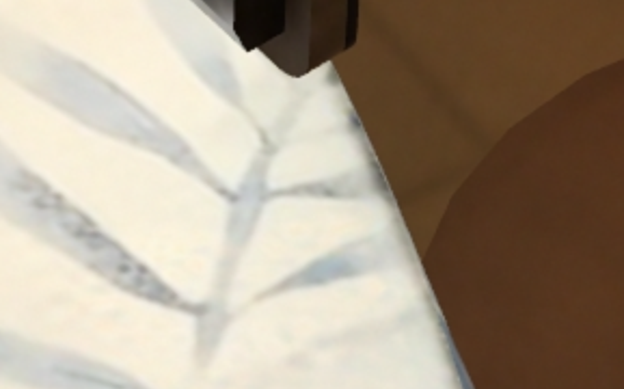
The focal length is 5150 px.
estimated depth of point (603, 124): 4.6 ft
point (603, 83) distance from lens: 4.6 ft
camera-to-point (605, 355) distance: 4.4 ft
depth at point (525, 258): 4.5 ft
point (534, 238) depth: 4.5 ft
